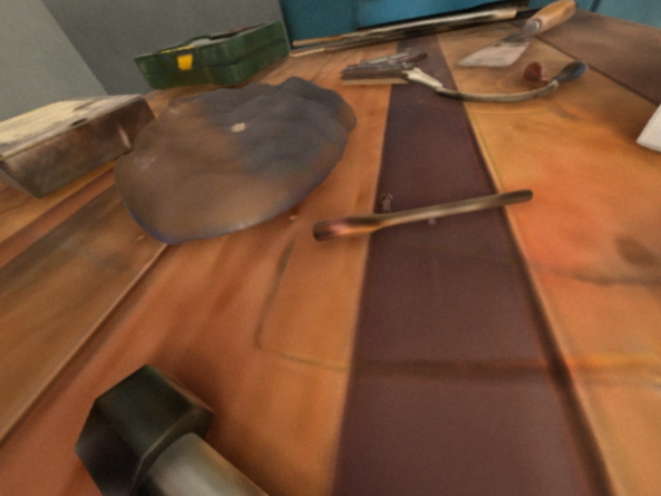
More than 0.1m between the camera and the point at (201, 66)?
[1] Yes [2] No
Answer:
1
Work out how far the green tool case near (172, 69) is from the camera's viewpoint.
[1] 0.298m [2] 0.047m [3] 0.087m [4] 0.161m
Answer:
1
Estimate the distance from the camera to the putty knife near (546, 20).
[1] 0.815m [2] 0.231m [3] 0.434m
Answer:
2
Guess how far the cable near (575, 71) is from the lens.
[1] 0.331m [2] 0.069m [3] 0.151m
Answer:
3
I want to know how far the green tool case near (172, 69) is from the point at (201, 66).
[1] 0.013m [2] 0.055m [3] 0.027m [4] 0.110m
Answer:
2
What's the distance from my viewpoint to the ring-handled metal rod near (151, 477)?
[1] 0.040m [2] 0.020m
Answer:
1
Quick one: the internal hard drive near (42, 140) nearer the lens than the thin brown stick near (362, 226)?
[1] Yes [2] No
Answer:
2
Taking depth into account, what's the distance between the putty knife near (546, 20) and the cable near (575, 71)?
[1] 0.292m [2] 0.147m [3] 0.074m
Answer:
2
